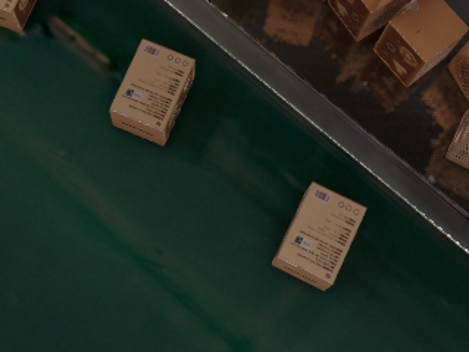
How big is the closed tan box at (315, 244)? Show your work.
Real span ≈ 11.6 cm
Edges: (300, 278), (339, 194)
Apparent span = √((339 − 300)² + (278 − 194)²) = 93 px
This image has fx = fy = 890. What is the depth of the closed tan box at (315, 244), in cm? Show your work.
Depth = focal length × real span ÷ apparent span = 890 × 11.6 ÷ 93 = 111.0 cm
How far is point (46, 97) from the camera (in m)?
1.18
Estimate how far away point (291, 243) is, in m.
1.07
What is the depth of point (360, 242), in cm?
114.2
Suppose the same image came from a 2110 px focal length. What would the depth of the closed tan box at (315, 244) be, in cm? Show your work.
Depth = focal length × real span ÷ apparent span = 2110 × 11.6 ÷ 93 = 263.2 cm
